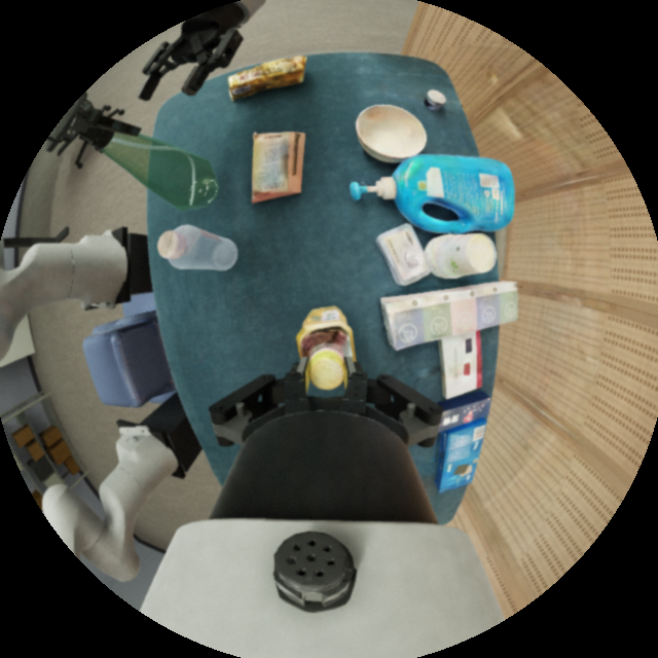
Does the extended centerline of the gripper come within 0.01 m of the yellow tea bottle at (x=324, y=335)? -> no
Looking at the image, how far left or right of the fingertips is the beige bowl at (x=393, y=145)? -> About 0.117 m right, I think.
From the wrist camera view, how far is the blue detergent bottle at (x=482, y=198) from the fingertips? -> Around 0.356 m, I'd say.
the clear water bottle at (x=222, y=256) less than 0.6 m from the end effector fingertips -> yes
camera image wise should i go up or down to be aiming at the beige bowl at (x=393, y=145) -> Needs to go up.
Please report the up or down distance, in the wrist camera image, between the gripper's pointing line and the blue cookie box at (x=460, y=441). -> Estimate: 0.242 m down.
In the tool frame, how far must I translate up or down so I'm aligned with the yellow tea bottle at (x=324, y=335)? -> Move the gripper 0.022 m up.
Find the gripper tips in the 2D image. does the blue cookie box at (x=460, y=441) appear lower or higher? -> In the 2D image, the blue cookie box at (x=460, y=441) appears lower than the gripper tips.
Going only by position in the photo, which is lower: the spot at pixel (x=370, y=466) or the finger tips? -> In the photo, the spot at pixel (x=370, y=466) appears lower than the finger tips.
